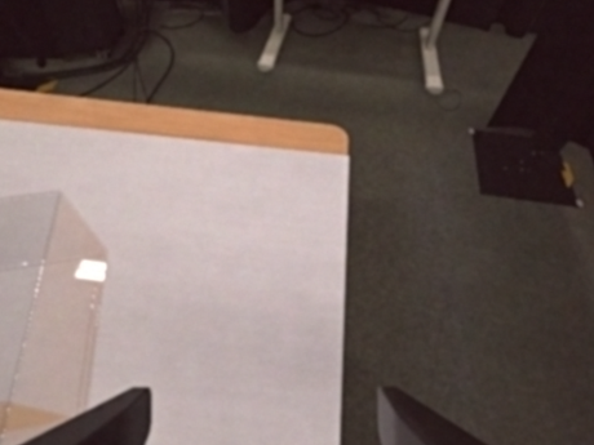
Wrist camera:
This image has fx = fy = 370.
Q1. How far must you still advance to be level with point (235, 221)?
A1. 337 mm.

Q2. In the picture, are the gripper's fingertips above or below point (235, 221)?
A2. Below.

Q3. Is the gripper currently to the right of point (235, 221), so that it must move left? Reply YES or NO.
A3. YES.

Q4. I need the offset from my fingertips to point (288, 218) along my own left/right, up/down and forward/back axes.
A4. 3 mm right; 11 mm up; 340 mm forward.

